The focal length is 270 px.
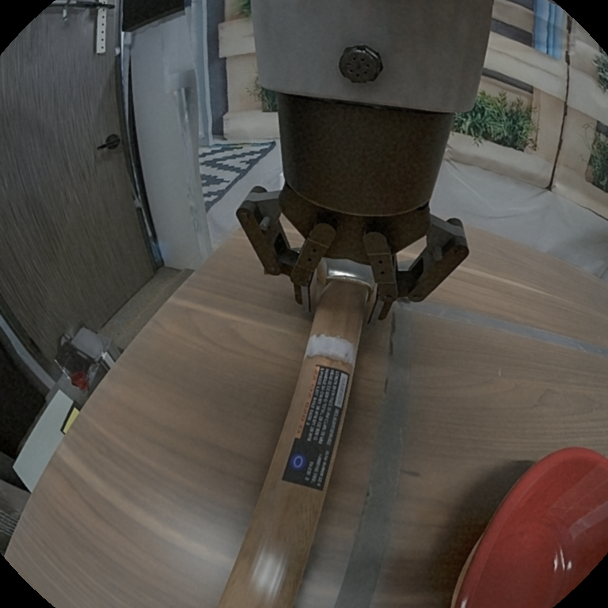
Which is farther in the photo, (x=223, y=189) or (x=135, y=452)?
(x=223, y=189)

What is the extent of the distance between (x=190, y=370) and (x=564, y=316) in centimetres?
45.0

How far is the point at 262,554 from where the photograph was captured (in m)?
0.084

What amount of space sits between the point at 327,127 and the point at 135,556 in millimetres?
227

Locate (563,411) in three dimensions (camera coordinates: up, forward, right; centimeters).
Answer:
(-9.9, 15.4, 24.0)

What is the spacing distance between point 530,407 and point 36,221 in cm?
159.2

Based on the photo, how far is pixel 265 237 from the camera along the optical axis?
162mm

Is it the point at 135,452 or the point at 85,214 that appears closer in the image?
the point at 135,452

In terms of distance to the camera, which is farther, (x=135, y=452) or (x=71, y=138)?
(x=71, y=138)

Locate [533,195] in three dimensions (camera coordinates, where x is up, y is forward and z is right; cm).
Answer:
(20.3, 35.1, 43.1)

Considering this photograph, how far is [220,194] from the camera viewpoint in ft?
1.809

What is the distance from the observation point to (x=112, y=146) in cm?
103.3

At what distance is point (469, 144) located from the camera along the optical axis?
336 mm

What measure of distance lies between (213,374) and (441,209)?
46.0 cm

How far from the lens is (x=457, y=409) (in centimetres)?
16.9

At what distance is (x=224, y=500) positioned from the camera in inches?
4.80

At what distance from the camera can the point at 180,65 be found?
866mm

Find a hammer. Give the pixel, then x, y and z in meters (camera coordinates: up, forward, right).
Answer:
(282, 542), at (-0.108, 0.089, -0.010)
